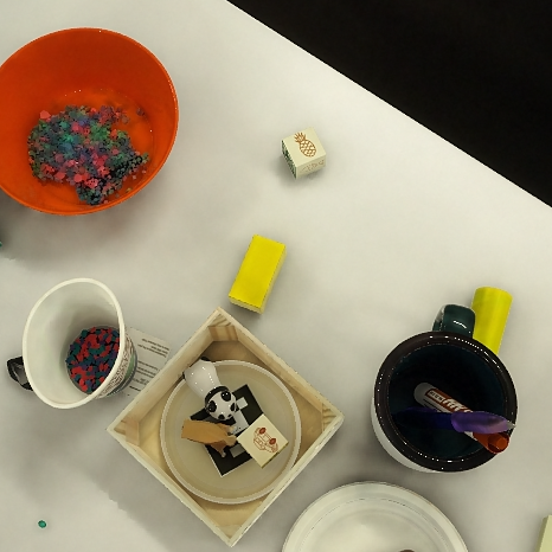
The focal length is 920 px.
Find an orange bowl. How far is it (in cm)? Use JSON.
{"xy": [147, 90], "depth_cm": 83.7}
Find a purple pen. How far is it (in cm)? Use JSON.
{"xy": [488, 425], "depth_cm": 63.4}
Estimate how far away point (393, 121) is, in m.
0.846
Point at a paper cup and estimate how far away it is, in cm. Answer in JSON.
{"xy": [63, 307], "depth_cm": 73.1}
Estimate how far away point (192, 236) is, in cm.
82.5
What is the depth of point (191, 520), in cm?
75.4
